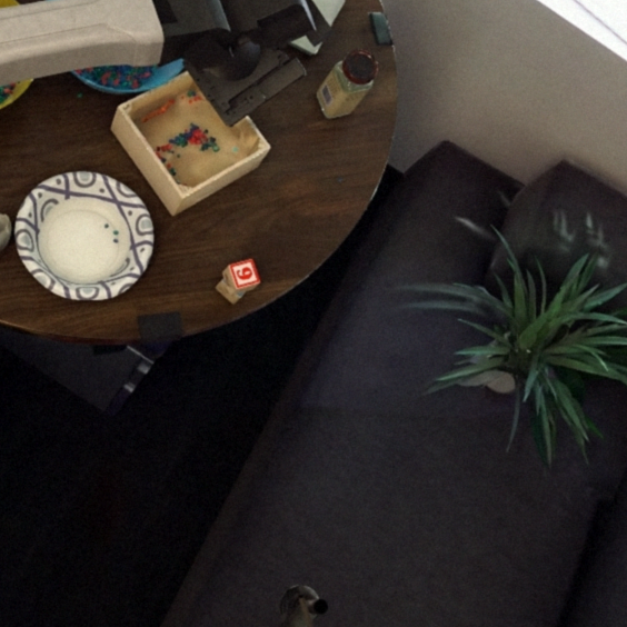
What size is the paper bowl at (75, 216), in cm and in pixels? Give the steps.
True size ≈ 14.9 cm
Opposite edges: (15, 235), (153, 235)
Apparent size = 153 - 15 = 138 px
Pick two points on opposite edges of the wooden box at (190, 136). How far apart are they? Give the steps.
True size ≈ 14.2 cm
Opposite edges: (155, 87), (225, 186)
Apparent size = sqrt((225 - 155)^2 + (186 - 87)^2) = 121 px
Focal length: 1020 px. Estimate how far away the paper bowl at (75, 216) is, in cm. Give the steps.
Distance from the camera = focal length * true size / apparent size = 1020 * 14.9 / 138 = 110.1 cm
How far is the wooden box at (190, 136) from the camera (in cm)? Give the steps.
Distance from the camera = focal length * true size / apparent size = 1020 * 14.2 / 121 = 119.7 cm
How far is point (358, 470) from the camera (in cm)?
189.0
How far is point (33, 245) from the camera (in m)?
1.135
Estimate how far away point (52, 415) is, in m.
2.106
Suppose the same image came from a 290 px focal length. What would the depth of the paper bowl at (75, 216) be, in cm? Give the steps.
Distance from the camera = focal length * true size / apparent size = 290 * 14.9 / 138 = 31.3 cm
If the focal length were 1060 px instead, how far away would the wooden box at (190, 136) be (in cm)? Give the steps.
Distance from the camera = focal length * true size / apparent size = 1060 * 14.2 / 121 = 124.4 cm
